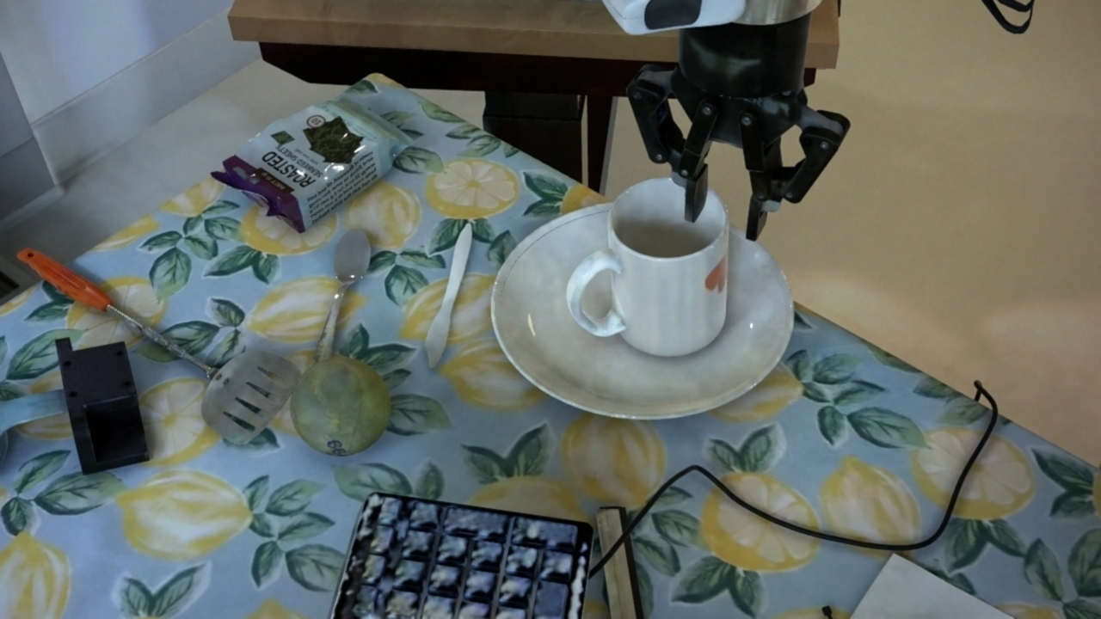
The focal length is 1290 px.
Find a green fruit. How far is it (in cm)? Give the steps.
Pixel: (349, 415)
Edges: (289, 406), (391, 406)
Size in pixels = 391 − 289 = 102 px
True size ≈ 6.7 cm
Depth = focal length × true size / size in pixels = 1290 × 6.7 / 102 = 84.7 cm
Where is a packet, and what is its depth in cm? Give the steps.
Pixel: (292, 173)
Edges: (283, 118), (347, 202)
Size in pixels = √((347 − 283)² + (202 − 118)²) = 106 px
True size ≈ 9.2 cm
Depth = focal length × true size / size in pixels = 1290 × 9.2 / 106 = 112.0 cm
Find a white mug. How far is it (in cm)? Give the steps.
Pixel: (689, 310)
Edges: (599, 250), (726, 282)
Size in pixels = √((726 − 599)² + (282 − 250)²) = 131 px
True size ≈ 9.3 cm
Depth = focal length × true size / size in pixels = 1290 × 9.3 / 131 = 91.6 cm
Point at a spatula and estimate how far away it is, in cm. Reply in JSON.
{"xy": [213, 414], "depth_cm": 89.5}
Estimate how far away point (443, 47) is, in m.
1.30
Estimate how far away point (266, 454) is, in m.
0.88
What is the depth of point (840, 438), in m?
0.88
